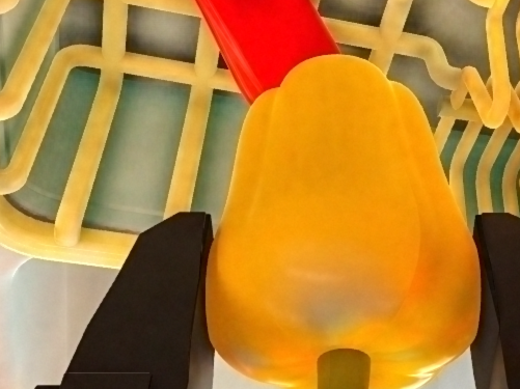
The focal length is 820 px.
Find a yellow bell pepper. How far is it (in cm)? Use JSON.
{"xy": [316, 276], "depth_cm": 12.1}
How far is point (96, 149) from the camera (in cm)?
22.3
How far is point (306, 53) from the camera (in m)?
0.204
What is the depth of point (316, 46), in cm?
20.5
